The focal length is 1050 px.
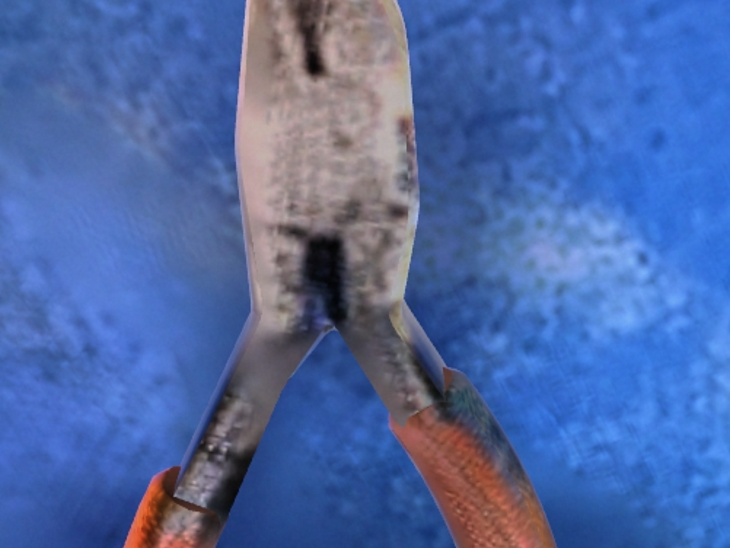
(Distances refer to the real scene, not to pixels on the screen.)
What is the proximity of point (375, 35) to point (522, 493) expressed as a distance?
1.71 inches

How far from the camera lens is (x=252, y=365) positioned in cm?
9.0

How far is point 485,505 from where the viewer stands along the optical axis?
9.4 centimetres

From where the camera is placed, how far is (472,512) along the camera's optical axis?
0.094 meters

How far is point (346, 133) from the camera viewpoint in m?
0.082

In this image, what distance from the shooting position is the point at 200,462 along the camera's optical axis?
94mm

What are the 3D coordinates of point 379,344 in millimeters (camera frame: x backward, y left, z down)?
(-89, -1, 6)

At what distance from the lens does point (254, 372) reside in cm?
9.0

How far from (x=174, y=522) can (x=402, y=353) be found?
26mm

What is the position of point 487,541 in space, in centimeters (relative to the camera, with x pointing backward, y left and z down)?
(-9.5, -1.1, 2.4)

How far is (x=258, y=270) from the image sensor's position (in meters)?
0.086

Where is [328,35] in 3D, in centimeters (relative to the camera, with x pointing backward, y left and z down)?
(-7.9, 0.3, -1.8)

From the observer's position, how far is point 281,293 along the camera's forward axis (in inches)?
3.44

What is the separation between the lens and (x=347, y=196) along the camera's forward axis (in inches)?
3.30
